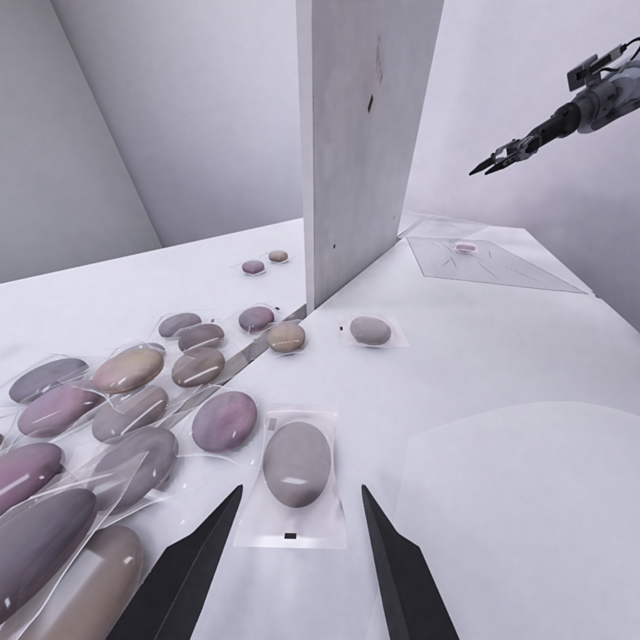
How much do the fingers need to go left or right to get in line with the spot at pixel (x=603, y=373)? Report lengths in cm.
right: 31.0 centimetres

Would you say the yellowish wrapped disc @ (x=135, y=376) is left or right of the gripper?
left

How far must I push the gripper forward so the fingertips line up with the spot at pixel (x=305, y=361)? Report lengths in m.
~0.118 metres

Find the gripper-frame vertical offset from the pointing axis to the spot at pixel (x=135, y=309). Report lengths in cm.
up: 9.8 centimetres

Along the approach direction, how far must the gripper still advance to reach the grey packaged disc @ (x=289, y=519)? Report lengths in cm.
~0.7 centimetres

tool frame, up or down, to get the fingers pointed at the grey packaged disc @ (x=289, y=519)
down

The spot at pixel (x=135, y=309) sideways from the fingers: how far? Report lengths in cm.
left: 26.5 centimetres

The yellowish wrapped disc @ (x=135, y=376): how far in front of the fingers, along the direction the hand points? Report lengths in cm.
~5.2 centimetres

